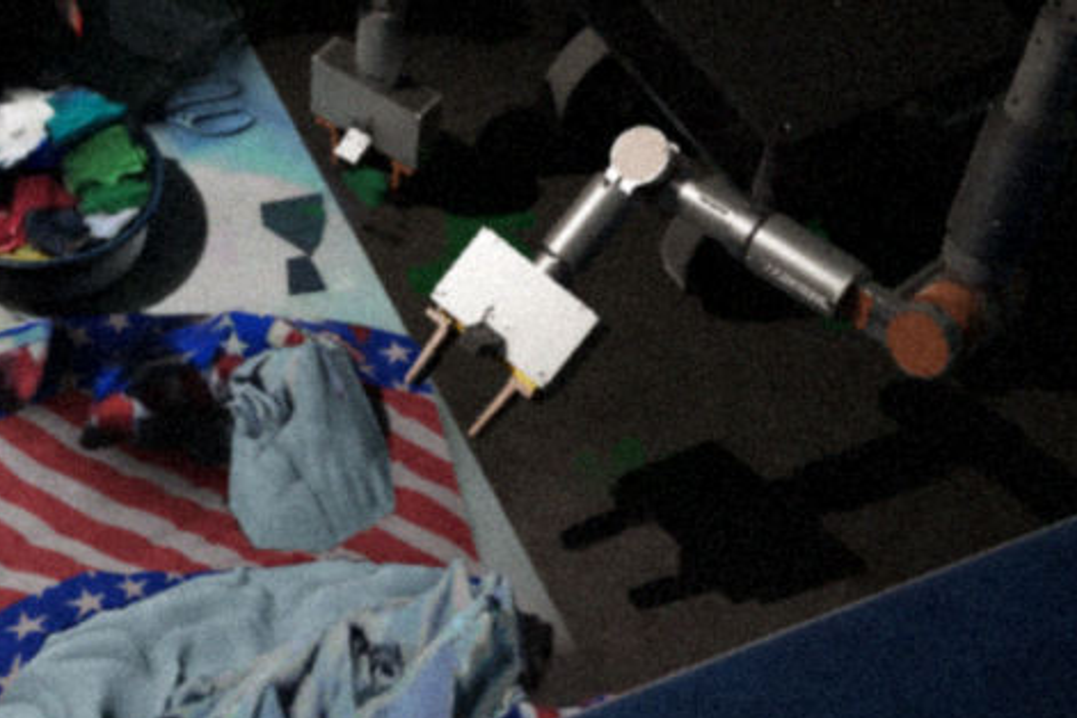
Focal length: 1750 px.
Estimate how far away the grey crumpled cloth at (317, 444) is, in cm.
178.4
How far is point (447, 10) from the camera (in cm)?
223.7
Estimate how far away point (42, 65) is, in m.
2.08
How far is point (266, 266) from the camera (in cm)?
195.5
